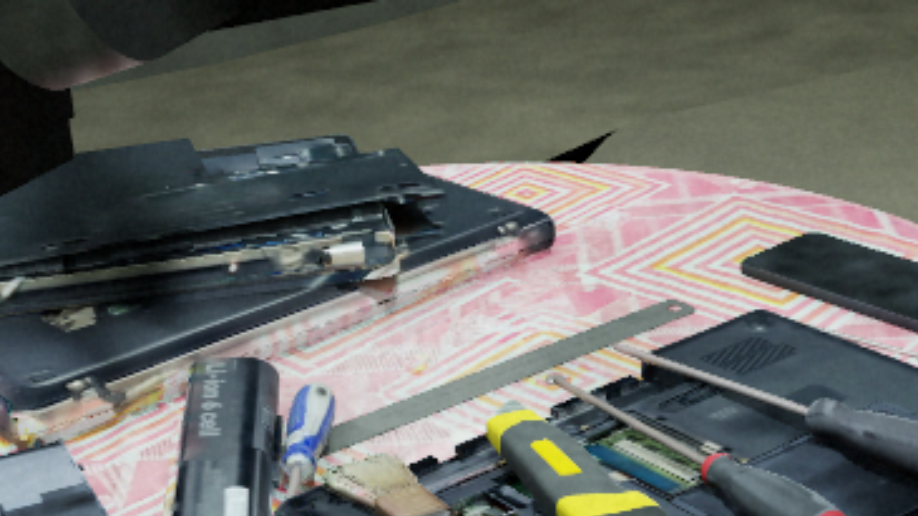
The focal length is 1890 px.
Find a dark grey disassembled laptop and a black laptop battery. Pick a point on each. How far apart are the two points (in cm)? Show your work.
Dark grey disassembled laptop: at (310, 222), depth ~ 120.0 cm
Black laptop battery: at (227, 401), depth ~ 102.3 cm
Gap in the image plane ~ 11.4 cm
Depth gap = 120.0 - 102.3 = 17.7 cm
Straight-line distance = sqrt(gap in the image plane**2 + depth gap**2) = sqrt(11.4**2 + 17.7**2) = 21.1 cm
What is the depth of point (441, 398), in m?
1.055
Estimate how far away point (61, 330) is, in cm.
110.3
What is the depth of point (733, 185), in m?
1.347
